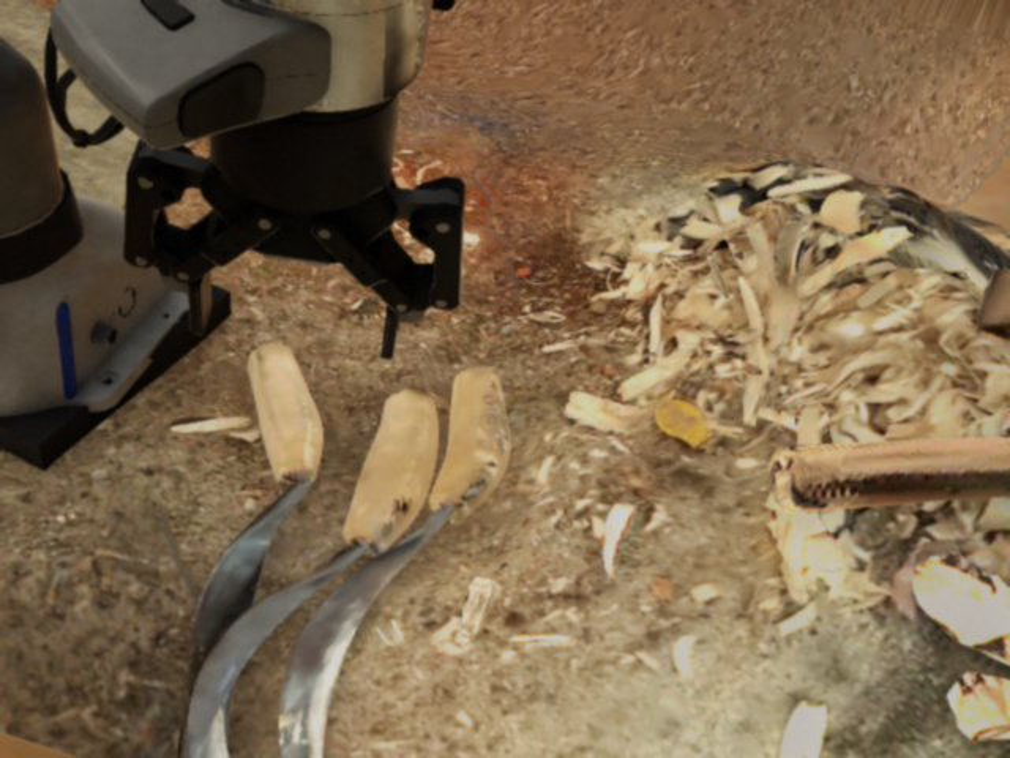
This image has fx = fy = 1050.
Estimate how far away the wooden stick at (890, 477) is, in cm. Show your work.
Real size ~ 3.9 cm
Edges: (888, 440), (892, 505)
Size in the image = sqrt((892 - 888)**2 + (505 - 440)**2) = 65 px
Distance = focal length * real size / size in the image = 1050 * 3.9 / 65 = 63.0 cm
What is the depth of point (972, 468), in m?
0.627
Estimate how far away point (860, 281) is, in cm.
83.3
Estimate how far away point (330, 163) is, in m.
0.399
